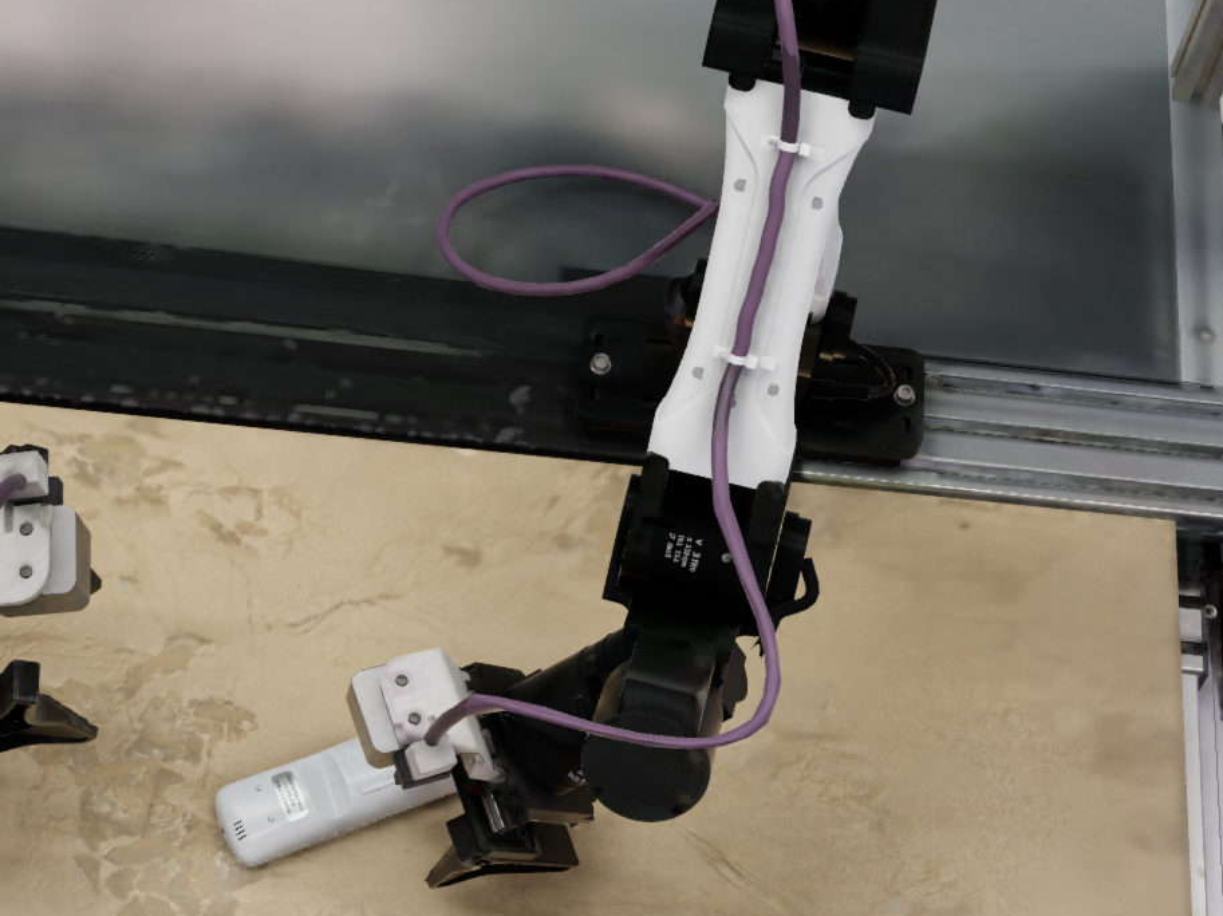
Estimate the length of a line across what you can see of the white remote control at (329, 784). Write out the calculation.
Physical size ≈ 4.5 cm
Endpoints: (317, 752), (347, 832)
Size in pixels = √((347 − 317)² + (832 − 752)²) = 85 px
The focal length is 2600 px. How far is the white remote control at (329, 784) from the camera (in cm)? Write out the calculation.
Distance from the camera = focal length × physical size / size in pixels = 2600 × 4.5 / 85 = 137.6 cm
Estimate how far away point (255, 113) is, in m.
1.578
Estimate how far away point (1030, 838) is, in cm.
139.2
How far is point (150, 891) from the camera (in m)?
1.329
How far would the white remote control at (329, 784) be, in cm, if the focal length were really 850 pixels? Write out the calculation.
Distance from the camera = focal length × physical size / size in pixels = 850 × 4.5 / 85 = 45.0 cm
